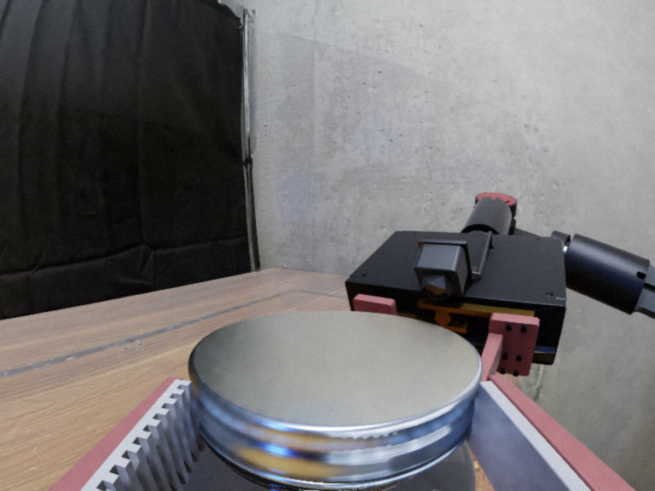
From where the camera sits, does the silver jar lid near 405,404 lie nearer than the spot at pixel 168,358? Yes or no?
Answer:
Yes.
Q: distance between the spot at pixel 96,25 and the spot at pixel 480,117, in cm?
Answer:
About 95.6cm.
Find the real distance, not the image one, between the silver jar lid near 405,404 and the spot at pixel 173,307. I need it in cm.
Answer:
About 59.8cm.
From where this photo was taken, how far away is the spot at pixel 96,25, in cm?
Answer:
About 47.7cm.
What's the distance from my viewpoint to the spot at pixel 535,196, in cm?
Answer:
About 65.0cm.
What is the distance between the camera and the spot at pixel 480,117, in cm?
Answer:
About 70.3cm.
